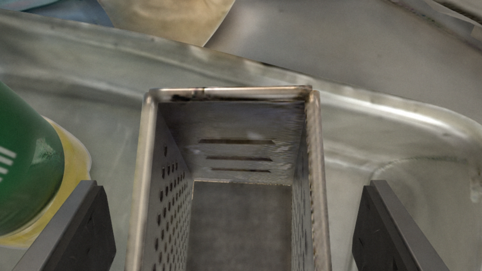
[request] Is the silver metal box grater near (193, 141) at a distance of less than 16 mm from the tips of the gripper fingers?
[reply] No
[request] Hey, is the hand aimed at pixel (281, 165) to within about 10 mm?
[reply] No
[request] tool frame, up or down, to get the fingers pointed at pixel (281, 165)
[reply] down
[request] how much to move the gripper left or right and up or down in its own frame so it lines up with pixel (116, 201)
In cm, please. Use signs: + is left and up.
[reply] [+7.5, -7.5]
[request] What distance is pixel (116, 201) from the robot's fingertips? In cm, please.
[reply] 14.9
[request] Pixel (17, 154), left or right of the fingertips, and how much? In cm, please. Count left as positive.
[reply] +8.6
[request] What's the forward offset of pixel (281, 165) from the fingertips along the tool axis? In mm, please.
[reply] 60
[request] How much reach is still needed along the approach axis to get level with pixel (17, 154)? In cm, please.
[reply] 4.6
